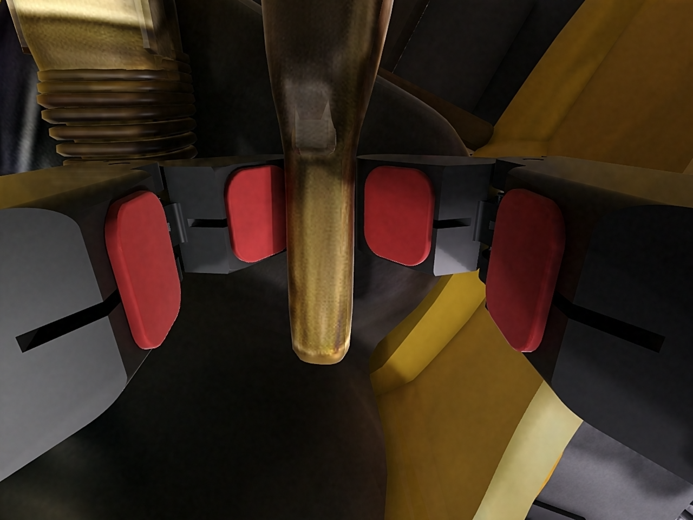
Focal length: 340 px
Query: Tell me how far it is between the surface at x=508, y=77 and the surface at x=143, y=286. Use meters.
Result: 0.290
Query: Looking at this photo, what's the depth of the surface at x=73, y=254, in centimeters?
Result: 5.6
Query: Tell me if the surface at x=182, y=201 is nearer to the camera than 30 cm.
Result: Yes.
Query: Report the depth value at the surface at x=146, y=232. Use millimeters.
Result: 76
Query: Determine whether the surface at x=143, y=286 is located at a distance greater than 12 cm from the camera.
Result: No.
